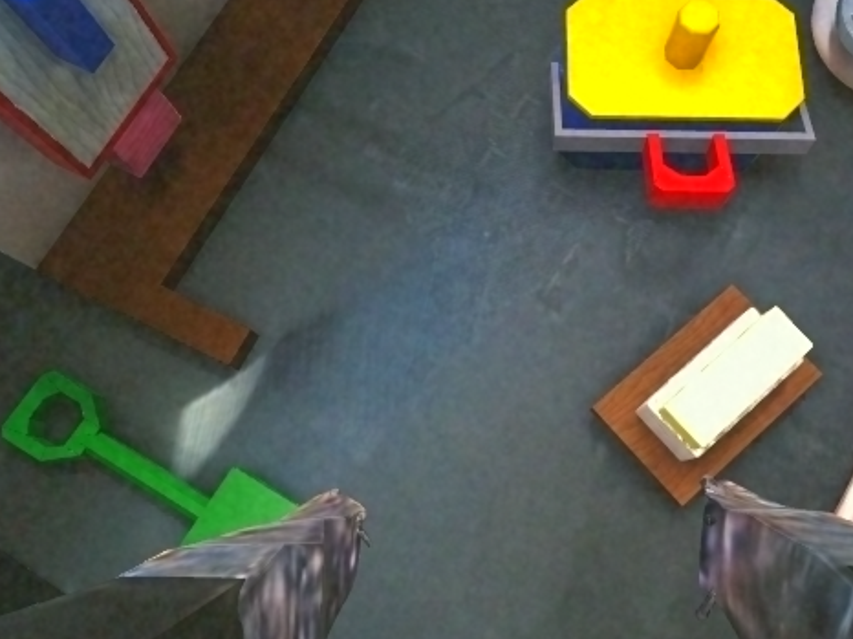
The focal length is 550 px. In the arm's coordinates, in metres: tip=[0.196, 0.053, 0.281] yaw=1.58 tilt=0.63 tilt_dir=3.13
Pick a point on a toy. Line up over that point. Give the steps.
Toy: pixel (612, 147)
Where the gripper would land: (499, 512)
Offset right in the image ≈ 0.060 m
Offset up in the image ≈ 0.187 m
Image right, in the arm's axes = (cos(yaw), sin(yaw)) = (cos(1.58), sin(1.58)) = (-0.009, 1.000)
Image up, in the arm's axes = (-sin(yaw), cos(yaw)) = (-1.000, -0.009)
Move = offset right · image right + offset up · image up = 0.060 · (-0.009, 1.000) + 0.187 · (-1.000, -0.009) = (-0.188, 0.058) m
Target = tip + move = (0.196, 0.053) + (-0.188, 0.058) = (0.008, 0.111) m
Distance to move = √((-0.188)² + 0.058²) = 0.197 m
Lined up before moving (within 0.02 m)? 0.197 ≥ 0.02, so no
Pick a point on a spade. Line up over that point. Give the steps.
Spade: pixel (244, 495)
Where the gripper would land: (499, 512)
Offset right in the image ≈ -0.126 m
Offset up in the image ≈ 0.009 m
Image right, in the arm's axes = (cos(yaw), sin(yaw)) = (cos(1.58), sin(1.58)) = (-0.009, 1.000)
Image up, in the arm's axes = (-sin(yaw), cos(yaw)) = (-1.000, -0.009)
Move = offset right · image right + offset up · image up = -0.126 · (-0.009, 1.000) + 0.009 · (-1.000, -0.009) = (-0.008, -0.126) m
Target = tip + move = (0.196, 0.053) + (-0.008, -0.126) = (0.188, -0.073) m
Distance to move = √((-0.008)² + (-0.126)²) = 0.126 m
Lined up before moving (within 0.02 m)? 0.126 ≥ 0.02, so no
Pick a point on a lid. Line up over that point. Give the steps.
Lid: pixel (632, 64)
Where the gripper would land: (499, 512)
Offset right in the image ≈ 0.069 m
Offset up in the image ≈ 0.227 m
Image right, in the arm's axes = (cos(yaw), sin(yaw)) = (cos(1.58), sin(1.58)) = (-0.009, 1.000)
Image up, in the arm's axes = (-sin(yaw), cos(yaw)) = (-1.000, -0.009)
Move = offset right · image right + offset up · image up = 0.069 · (-0.009, 1.000) + 0.227 · (-1.000, -0.009) = (-0.228, 0.067) m
Target = tip + move = (0.196, 0.053) + (-0.228, 0.067) = (-0.032, 0.120) m
Distance to move = √((-0.228)² + 0.067²) = 0.238 m
Lined up before moving (within 0.02 m)? 0.238 ≥ 0.02, so no
